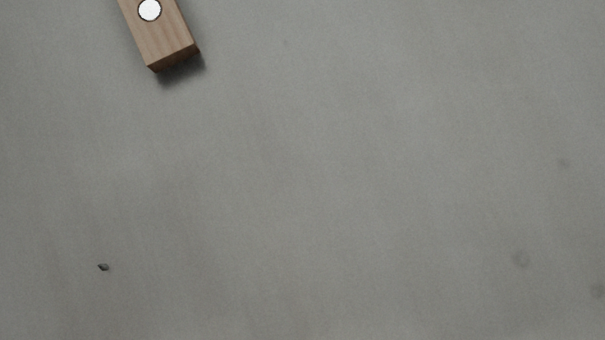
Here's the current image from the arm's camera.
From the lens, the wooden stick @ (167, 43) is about 119 mm away.
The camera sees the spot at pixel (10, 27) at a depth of 129 mm.
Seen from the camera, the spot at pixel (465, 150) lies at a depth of 121 mm.
